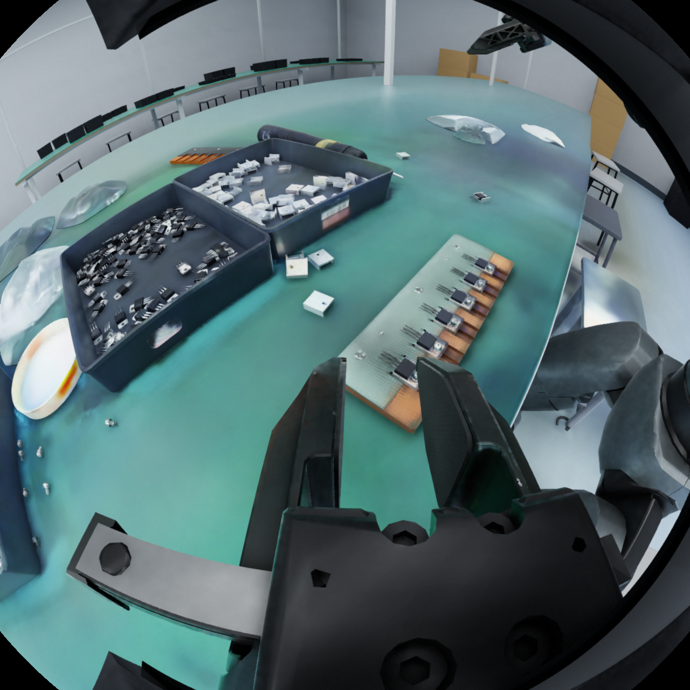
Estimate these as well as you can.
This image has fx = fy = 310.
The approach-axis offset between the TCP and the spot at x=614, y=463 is 0.024 metres.
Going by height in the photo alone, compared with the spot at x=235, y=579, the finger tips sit higher.
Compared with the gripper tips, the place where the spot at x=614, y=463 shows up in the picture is lower.
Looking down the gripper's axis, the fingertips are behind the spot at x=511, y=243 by 0.198 metres.
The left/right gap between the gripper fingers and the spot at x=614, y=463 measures 0.220 metres to the right.
